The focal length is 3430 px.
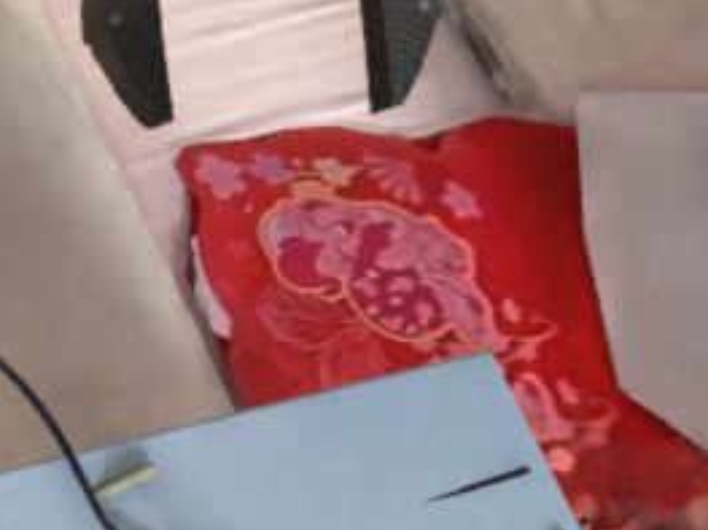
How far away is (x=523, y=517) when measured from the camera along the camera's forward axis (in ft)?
4.335

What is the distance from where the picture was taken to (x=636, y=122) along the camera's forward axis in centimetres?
181.0

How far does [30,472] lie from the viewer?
49.42 inches

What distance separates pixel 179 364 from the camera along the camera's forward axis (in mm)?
1629

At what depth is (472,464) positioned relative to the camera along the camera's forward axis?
4.353 feet

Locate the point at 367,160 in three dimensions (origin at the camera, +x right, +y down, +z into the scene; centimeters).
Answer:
(0.7, -5.3, 174.2)

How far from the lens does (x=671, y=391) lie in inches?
67.37

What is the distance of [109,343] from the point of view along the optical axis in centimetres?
162.3

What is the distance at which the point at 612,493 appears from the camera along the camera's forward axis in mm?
1678

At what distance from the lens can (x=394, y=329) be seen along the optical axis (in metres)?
1.685
